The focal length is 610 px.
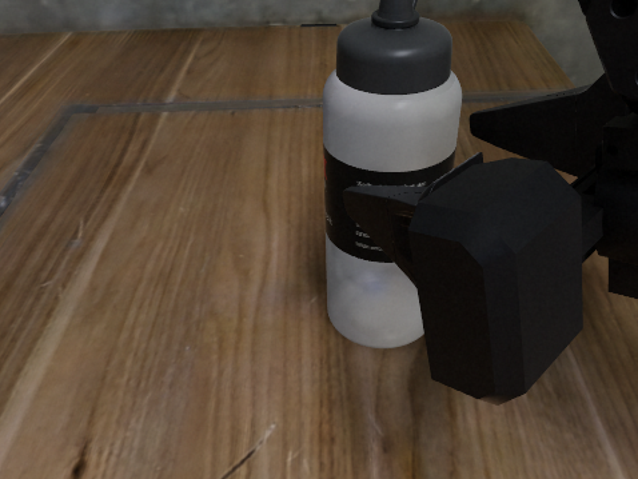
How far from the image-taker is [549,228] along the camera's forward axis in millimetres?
155

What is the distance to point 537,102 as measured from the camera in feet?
0.891

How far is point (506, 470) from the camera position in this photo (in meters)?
0.272

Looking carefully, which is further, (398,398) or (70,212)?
(70,212)

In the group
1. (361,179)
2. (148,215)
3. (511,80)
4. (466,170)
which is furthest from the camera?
(511,80)

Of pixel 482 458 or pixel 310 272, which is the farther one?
pixel 310 272

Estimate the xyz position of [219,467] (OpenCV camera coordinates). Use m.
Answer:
(-0.045, 0.104, 0.275)

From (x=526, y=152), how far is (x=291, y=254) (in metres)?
0.167

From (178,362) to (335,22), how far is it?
54.9 cm

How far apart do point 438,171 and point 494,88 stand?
36.3 cm

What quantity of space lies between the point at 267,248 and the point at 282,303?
0.177 ft

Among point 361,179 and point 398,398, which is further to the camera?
point 398,398

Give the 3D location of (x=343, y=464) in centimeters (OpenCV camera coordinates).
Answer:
(1.1, 10.2, 27.5)

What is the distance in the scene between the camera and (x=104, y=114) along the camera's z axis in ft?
1.876

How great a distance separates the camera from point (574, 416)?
293mm

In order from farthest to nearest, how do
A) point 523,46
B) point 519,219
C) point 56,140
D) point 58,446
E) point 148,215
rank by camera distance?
point 523,46
point 56,140
point 148,215
point 58,446
point 519,219

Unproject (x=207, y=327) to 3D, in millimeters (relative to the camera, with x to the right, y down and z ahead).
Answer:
(-64, 50, 346)

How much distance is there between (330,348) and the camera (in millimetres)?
331

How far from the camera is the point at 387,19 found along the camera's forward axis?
9.60 inches

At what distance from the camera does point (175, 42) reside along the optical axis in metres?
0.722

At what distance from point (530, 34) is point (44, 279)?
23.14 inches

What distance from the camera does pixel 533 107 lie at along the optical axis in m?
0.273

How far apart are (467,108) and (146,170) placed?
11.43 inches
